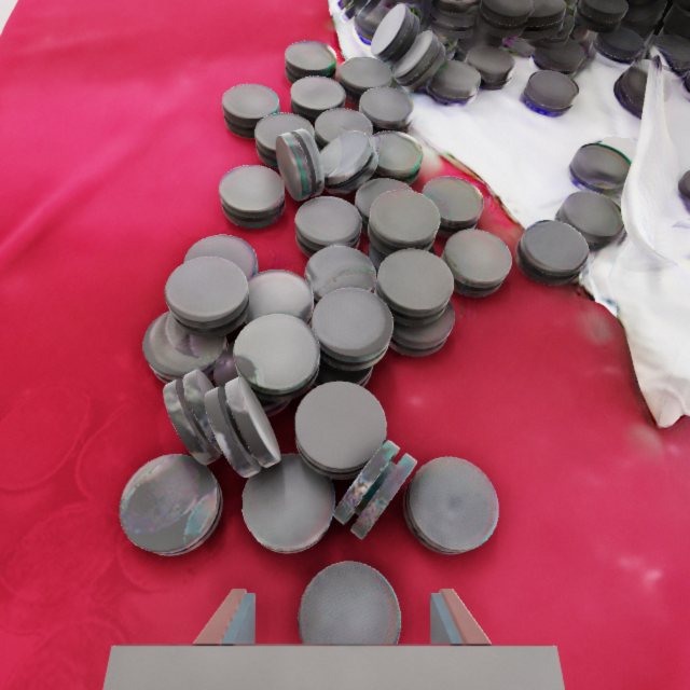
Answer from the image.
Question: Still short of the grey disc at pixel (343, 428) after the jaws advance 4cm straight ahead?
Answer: No

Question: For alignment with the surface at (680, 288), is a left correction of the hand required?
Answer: No

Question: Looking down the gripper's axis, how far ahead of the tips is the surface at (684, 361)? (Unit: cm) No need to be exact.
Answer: 5cm

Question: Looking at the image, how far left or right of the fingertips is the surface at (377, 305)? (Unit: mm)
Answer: 14mm right

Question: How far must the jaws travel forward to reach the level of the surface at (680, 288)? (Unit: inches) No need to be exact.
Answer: 2in

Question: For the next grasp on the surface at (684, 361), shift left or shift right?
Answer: Right

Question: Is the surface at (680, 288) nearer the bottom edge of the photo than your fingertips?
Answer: No

